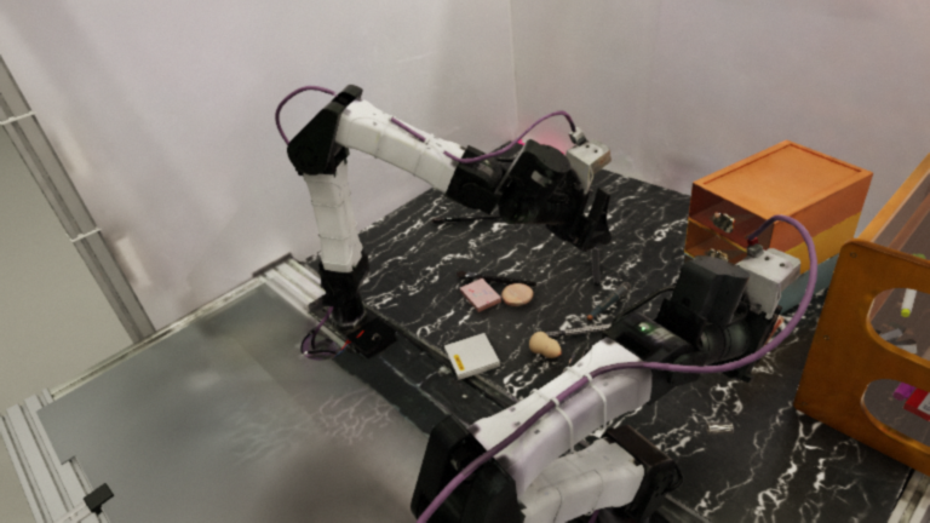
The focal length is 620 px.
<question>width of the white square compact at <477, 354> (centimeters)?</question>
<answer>7.8 centimetres</answer>
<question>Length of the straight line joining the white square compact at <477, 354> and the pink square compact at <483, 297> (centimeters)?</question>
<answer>15.3 centimetres</answer>
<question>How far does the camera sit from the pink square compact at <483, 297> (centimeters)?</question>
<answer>118.7 centimetres</answer>
